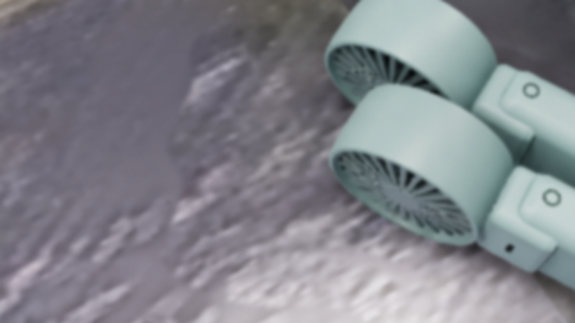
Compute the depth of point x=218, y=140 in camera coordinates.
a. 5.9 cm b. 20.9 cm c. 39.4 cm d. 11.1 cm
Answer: c. 39.4 cm
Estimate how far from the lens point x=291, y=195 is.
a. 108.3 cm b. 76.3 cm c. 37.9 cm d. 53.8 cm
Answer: c. 37.9 cm
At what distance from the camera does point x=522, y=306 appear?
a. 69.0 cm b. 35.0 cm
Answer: b. 35.0 cm
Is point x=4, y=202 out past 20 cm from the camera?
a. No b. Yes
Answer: b. Yes
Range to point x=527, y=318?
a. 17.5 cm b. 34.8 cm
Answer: b. 34.8 cm
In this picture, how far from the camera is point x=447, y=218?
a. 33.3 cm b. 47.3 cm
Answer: a. 33.3 cm
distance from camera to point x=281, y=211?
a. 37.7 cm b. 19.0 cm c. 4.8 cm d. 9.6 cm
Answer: a. 37.7 cm
